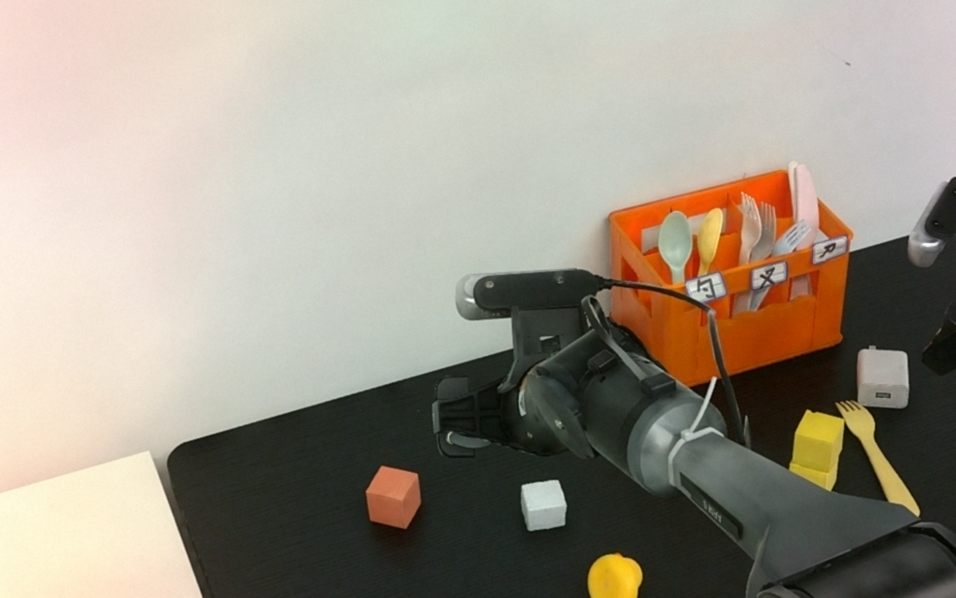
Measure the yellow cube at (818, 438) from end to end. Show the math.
Real size ≈ 4.8 cm
Edge pixels: (811, 468), (825, 414)
Apparent size = √((825 - 811)² + (468 - 414)²) = 56 px
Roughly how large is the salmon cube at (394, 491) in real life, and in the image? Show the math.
Real size ≈ 4.7 cm
Edge pixels: (387, 524), (399, 470)
Apparent size = √((399 - 387)² + (524 - 470)²) = 55 px
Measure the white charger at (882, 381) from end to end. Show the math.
Real size ≈ 5.5 cm
Edge pixels: (882, 350), (882, 407)
Apparent size = 407 - 350 = 57 px
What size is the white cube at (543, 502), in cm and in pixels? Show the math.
Real size ≈ 4.0 cm
Edge pixels: (540, 482), (547, 528)
Apparent size = √((547 - 540)² + (528 - 482)²) = 47 px
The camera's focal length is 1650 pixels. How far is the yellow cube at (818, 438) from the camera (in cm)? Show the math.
Distance = focal length · real size / apparent size = 1650 · 4.8 / 56 = 141.4 cm
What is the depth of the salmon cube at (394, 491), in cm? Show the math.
Distance = focal length · real size / apparent size = 1650 · 4.7 / 55 = 141.0 cm
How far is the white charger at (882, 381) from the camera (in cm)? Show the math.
Distance = focal length · real size / apparent size = 1650 · 5.5 / 57 = 159.2 cm
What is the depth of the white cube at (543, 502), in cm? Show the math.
Distance = focal length · real size / apparent size = 1650 · 4.0 / 47 = 140.4 cm
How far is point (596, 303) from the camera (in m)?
0.922
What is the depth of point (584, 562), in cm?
138.2
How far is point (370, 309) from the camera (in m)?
1.522
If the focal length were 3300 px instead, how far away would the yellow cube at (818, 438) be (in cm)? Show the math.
Distance = focal length · real size / apparent size = 3300 · 4.8 / 56 = 282.9 cm
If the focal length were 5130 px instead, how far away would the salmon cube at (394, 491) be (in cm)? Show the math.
Distance = focal length · real size / apparent size = 5130 · 4.7 / 55 = 438.4 cm
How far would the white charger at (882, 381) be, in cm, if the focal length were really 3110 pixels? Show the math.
Distance = focal length · real size / apparent size = 3110 · 5.5 / 57 = 300.1 cm
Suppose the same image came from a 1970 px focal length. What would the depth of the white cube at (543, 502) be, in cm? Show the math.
Distance = focal length · real size / apparent size = 1970 · 4.0 / 47 = 167.7 cm
